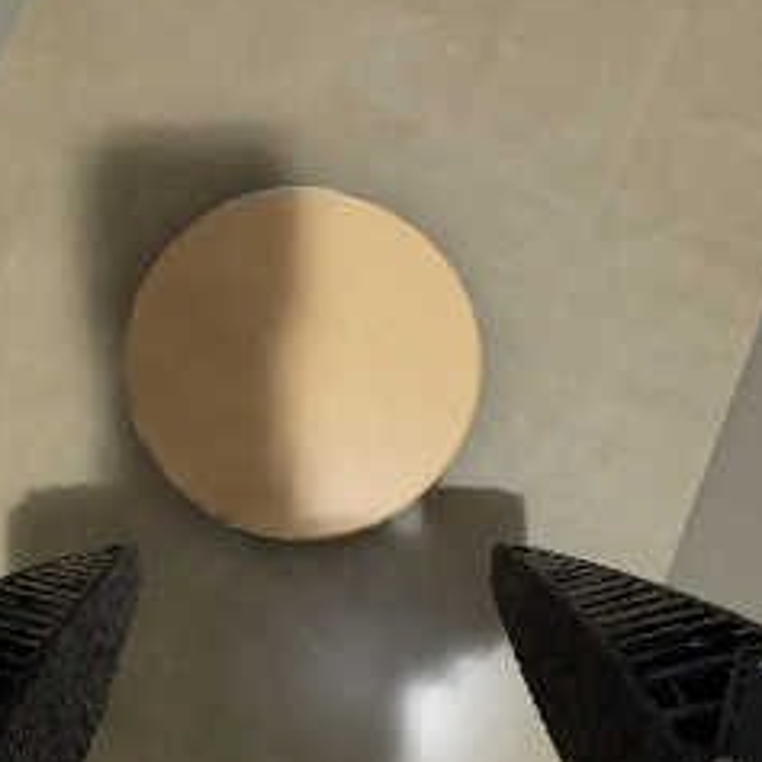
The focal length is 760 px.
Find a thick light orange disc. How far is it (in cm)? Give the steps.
Pixel: (326, 329)
Edges: (122, 363), (482, 363)
Span in the image = 482 − 122 = 360 px
Actual span ≈ 9.3 cm
Distance from the camera = focal length × actual span / span in the image = 760 × 9.3 / 360 = 19.6 cm
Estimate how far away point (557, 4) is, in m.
0.222
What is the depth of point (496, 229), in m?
0.216
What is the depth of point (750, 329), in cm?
21.3
